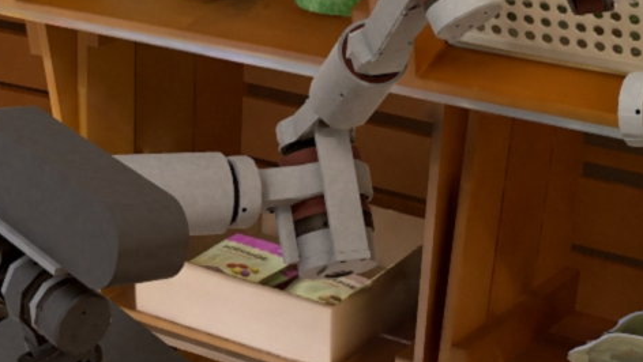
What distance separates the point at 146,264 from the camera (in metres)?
0.70

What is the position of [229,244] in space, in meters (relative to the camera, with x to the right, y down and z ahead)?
(-0.120, 0.082, 1.987)

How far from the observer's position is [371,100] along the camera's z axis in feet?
3.71

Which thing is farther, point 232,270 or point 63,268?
point 232,270

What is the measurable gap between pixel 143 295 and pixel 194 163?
711 millimetres

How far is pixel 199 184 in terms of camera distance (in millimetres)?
1191

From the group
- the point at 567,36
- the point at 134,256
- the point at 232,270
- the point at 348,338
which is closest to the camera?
the point at 134,256

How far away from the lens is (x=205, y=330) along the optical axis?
1.85 meters

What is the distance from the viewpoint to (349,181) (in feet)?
4.02

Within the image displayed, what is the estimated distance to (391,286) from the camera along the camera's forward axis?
1.86m

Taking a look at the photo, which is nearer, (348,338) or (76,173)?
(76,173)

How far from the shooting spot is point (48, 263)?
72.2 cm

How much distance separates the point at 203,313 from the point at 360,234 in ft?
2.17

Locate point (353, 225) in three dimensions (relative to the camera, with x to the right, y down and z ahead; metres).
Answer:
(0.025, 0.035, 1.215)

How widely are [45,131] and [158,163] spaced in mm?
423

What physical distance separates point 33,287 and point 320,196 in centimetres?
50.3

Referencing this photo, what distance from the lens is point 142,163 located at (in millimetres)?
1183
